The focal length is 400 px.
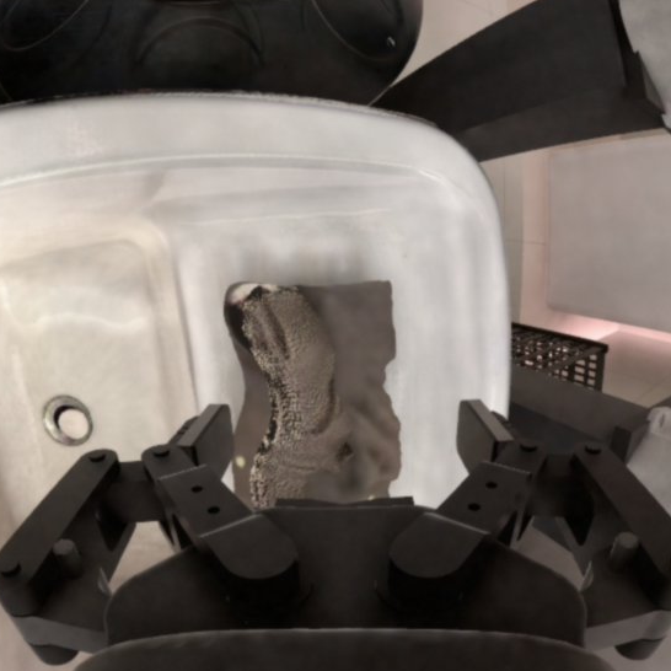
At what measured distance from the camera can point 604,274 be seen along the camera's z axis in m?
1.113

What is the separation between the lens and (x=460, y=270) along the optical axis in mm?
217

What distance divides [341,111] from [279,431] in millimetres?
160

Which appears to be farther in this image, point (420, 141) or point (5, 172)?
point (420, 141)

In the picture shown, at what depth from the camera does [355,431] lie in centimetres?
21.2

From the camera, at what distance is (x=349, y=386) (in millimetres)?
205

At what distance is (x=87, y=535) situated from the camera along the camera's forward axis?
0.241 feet

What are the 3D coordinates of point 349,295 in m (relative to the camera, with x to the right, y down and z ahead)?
(0.007, -0.021, 0.208)

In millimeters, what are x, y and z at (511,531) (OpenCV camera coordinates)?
(40, 45, 79)

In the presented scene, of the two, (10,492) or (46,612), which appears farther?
(10,492)

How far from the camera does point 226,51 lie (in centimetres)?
27.1

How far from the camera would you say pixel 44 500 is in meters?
0.073

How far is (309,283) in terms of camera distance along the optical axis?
0.238 metres

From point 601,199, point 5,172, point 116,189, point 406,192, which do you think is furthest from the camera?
point 601,199

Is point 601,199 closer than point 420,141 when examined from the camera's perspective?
No

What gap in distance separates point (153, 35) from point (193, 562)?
0.361 m

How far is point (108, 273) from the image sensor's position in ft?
1.233

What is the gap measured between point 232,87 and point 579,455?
35.2 cm

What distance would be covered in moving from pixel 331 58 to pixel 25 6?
1.008ft

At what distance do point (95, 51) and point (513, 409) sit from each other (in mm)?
562

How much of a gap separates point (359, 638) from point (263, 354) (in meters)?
0.176

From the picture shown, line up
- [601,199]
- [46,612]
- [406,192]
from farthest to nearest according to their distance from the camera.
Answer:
[601,199] > [406,192] > [46,612]

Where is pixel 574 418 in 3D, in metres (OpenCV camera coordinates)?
(0.260, 0.092, 0.381)
